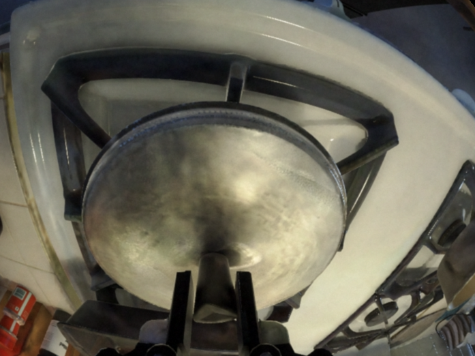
The z-distance from the camera to the burner grate seen at (469, 179) is 13.8cm.
To line up with the burner grate seen at (469, 179), the gripper must shift right.
